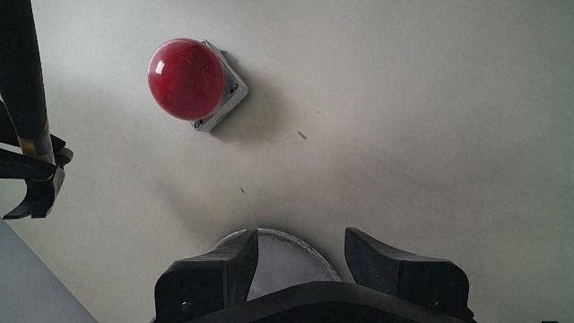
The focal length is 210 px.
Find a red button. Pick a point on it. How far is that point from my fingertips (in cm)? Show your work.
Where the fingertips would meet: pixel (301, 243), depth: about 14.4 cm
Red button: pixel (204, 88), depth: about 21.3 cm
Ahead = object depth - fingertip depth = 21.3 - 14.4 = 6.9 cm
Right of the fingertips: about -9.4 cm
Down from the fingertips: about -13.2 cm
Distance = sqrt(ahead^2 + right^2 + down^2) = sqrt(6.9^2 + (-9.4)^2 + (-13.2)^2) = 17.6 cm
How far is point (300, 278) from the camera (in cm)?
25.5
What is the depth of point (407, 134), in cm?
21.2
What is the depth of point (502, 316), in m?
0.197
